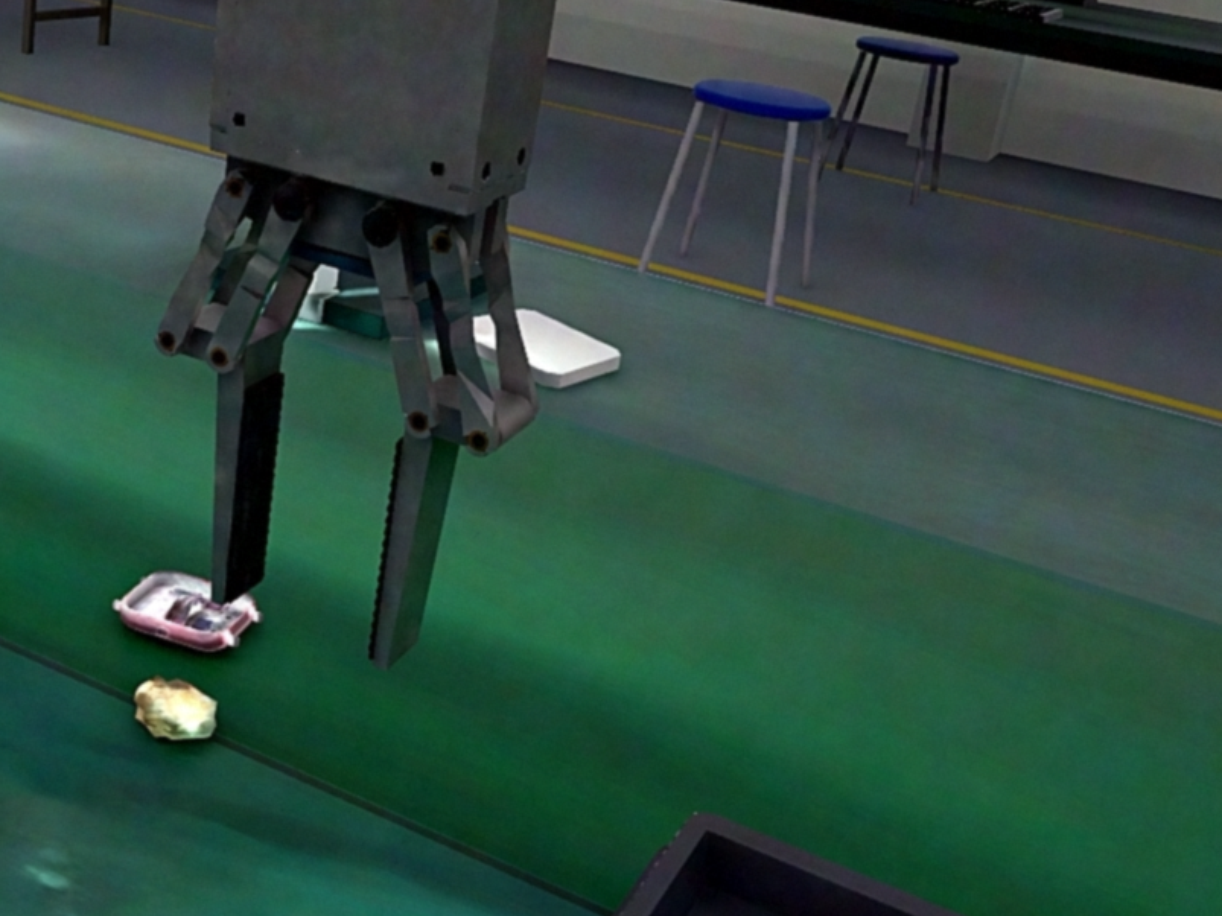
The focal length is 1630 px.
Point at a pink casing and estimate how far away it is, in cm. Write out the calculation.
Location: (186, 606)
Opposite edges: (129, 592), (244, 628)
Size in the image = √((244 - 129)² + (628 - 592)²) = 121 px
Physical size ≈ 4.8 cm
Distance from the camera = focal length · physical size / size in the image = 1630 · 4.8 / 121 = 64.7 cm
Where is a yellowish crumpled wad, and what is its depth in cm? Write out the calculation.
Location: (177, 702)
Opposite edges: (135, 702), (214, 715)
Size in the image = √((214 - 135)² + (715 - 702)²) = 80 px
Physical size ≈ 2.7 cm
Distance from the camera = focal length · physical size / size in the image = 1630 · 2.7 / 80 = 55.0 cm
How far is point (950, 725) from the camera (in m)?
0.634
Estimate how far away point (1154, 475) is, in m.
0.936
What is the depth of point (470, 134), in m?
0.413
